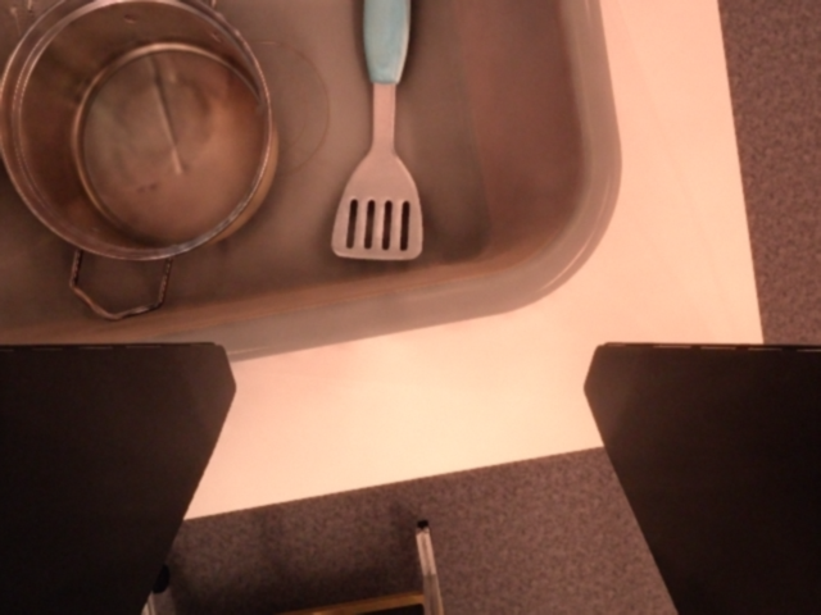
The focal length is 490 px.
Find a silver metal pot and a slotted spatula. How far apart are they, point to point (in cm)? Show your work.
Silver metal pot: at (113, 178), depth ~ 20.6 cm
Slotted spatula: at (373, 183), depth ~ 20.4 cm
Difference across the image ~ 11.1 cm
Depth difference = 20.6 - 20.4 = 0.2 cm
Total distance = sqrt(difference across the image**2 + depth difference**2) = sqrt(11.1**2 + 0.2**2) = 11.1 cm
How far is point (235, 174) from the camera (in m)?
0.21
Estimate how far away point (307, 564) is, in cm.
81.1
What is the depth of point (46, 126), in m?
0.19
